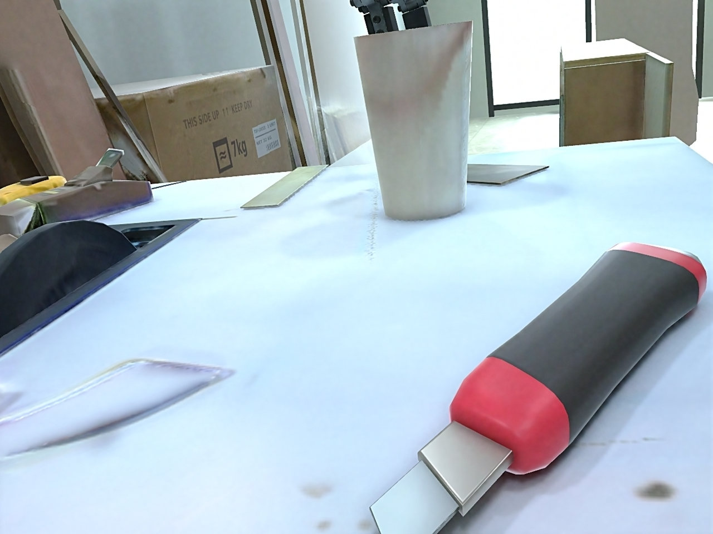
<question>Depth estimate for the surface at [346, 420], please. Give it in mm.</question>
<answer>Roughly 224 mm.</answer>
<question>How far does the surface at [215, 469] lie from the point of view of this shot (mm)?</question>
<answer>Looks like 208 mm.</answer>
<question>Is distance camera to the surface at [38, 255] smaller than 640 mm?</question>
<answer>Yes.</answer>
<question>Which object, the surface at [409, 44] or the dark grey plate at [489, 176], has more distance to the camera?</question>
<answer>The dark grey plate at [489, 176] is further.</answer>
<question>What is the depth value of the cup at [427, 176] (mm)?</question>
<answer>Somewhere near 429 mm.</answer>
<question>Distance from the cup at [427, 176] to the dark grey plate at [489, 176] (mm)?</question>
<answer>Looks like 114 mm.</answer>
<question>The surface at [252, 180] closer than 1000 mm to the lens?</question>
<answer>Yes.</answer>
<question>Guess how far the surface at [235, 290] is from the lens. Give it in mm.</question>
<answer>About 360 mm from the camera.</answer>
